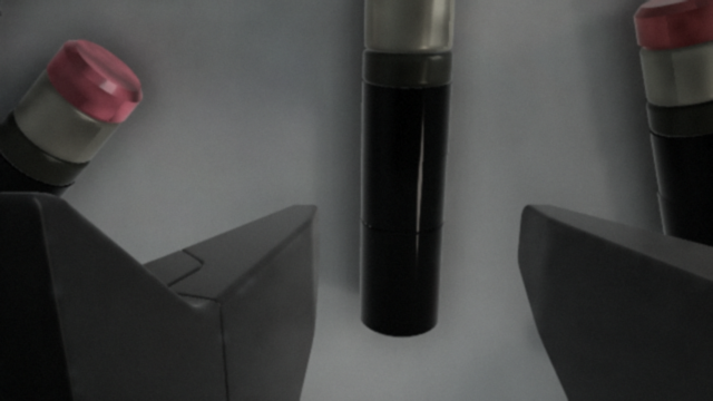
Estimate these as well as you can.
Which one is more in the foreground, point (642, 233) or point (413, 67)? Format: JSON
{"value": "point (642, 233)"}
In terms of distance from the camera, does point (274, 394) exceed point (57, 134)? Format: JSON
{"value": false}
How far off is point (274, 394) from point (311, 217)? (in inches) Format: JSON
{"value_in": 1.1}
Estimate how far point (413, 67) lies from point (642, 233) in the physical scene. (in inches) Format: JSON
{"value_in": 2.2}
How far are point (413, 39) and point (576, 271) from each other? (in inches) Format: JSON
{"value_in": 2.2}
what is distance of point (311, 217) to the camera
(in inches) Format: JSON
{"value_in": 3.4}
